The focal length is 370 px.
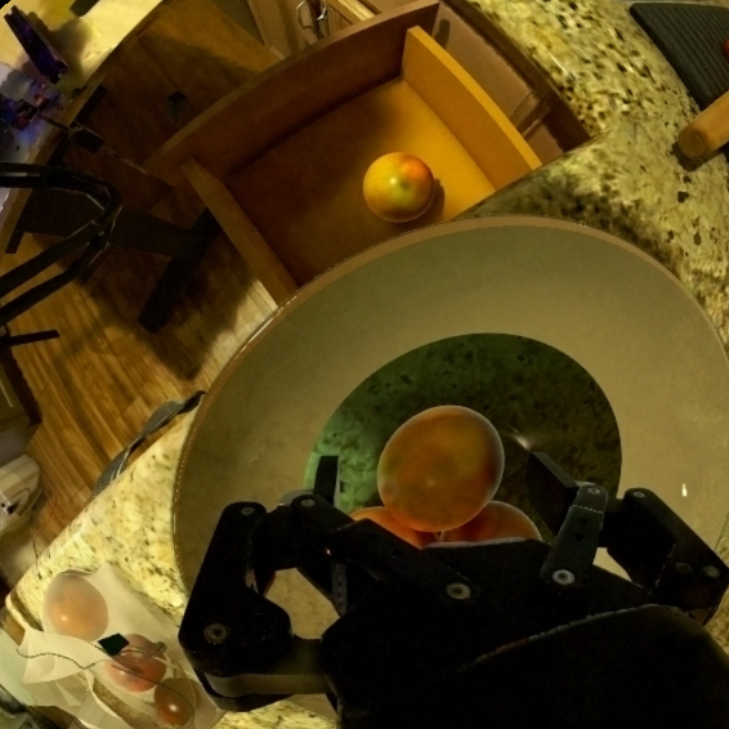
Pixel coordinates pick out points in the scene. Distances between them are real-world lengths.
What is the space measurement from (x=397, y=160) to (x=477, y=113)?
92 millimetres

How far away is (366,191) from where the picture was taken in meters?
0.310

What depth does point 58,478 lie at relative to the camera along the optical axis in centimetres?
121.4

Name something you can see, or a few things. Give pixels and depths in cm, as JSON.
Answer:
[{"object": "yellow orange fruit", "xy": [448, 488], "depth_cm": 14.0}, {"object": "translucent produce bag", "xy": [117, 658], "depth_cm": 16.9}, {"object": "wooden rolling pin", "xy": [694, 147], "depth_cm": 15.4}]

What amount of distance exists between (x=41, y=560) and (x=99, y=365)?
1121mm

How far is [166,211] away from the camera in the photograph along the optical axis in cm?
105.8

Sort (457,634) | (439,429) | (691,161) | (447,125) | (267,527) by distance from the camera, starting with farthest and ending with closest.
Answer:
(447,125), (691,161), (439,429), (267,527), (457,634)

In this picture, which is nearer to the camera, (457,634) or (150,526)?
(457,634)

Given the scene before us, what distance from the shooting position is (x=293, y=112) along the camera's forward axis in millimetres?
310

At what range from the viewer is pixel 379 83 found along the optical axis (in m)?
0.336

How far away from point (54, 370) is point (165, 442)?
146.9cm

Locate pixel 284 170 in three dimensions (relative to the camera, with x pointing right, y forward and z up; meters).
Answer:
(-0.086, 0.348, 0.208)

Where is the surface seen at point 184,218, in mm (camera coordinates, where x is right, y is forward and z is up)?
(-599, 1063, 497)

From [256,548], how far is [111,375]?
1384mm

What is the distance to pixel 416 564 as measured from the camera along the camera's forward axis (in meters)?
0.073

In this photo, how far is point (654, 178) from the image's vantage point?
7.41 inches

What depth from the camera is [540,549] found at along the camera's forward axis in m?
0.084

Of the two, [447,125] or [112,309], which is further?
[112,309]
